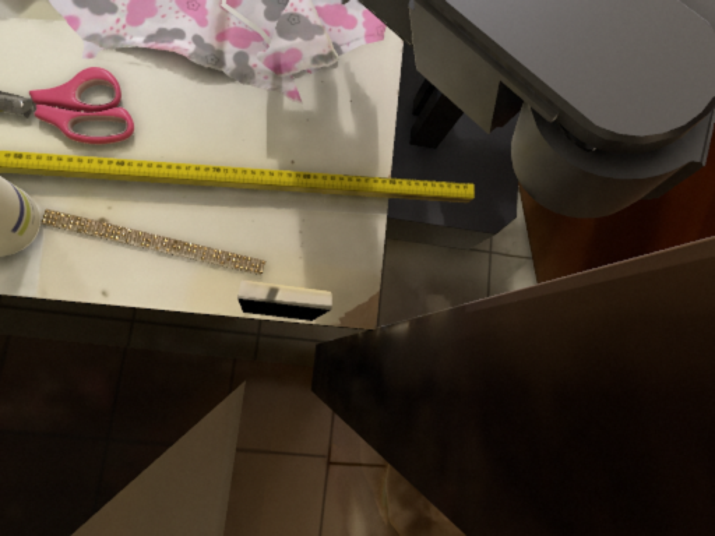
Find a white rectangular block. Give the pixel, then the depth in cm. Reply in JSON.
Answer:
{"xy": [306, 300], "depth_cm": 35.9}

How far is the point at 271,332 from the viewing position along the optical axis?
1512 millimetres

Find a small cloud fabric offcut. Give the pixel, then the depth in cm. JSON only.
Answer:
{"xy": [296, 28], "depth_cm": 60.5}

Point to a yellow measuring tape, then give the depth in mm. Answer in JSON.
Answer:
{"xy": [57, 169], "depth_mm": 518}

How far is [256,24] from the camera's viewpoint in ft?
1.98

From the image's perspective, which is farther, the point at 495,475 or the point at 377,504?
the point at 377,504

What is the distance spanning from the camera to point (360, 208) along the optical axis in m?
0.59

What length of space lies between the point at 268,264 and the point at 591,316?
407 millimetres

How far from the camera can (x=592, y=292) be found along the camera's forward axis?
0.20 metres

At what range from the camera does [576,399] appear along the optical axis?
0.20 meters

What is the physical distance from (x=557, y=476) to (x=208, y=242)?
439mm

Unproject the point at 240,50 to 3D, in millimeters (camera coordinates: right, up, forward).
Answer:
(-139, 259, 588)

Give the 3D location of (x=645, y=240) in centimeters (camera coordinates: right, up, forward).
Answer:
(69.2, 6.5, 118.3)

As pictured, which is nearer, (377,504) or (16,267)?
(16,267)

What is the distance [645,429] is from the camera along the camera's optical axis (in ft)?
0.54

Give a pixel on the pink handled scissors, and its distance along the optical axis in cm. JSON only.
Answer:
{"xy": [17, 103], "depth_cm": 53.1}

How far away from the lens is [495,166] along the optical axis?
57.92 inches

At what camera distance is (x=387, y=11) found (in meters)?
0.35

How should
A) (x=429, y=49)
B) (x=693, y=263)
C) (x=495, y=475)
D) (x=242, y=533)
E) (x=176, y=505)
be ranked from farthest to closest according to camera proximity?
1. (x=242, y=533)
2. (x=176, y=505)
3. (x=429, y=49)
4. (x=495, y=475)
5. (x=693, y=263)

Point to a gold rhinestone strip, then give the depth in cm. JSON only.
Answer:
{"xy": [71, 225], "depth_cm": 52.4}

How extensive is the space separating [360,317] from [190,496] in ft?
0.93

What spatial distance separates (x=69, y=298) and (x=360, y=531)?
4.066 ft
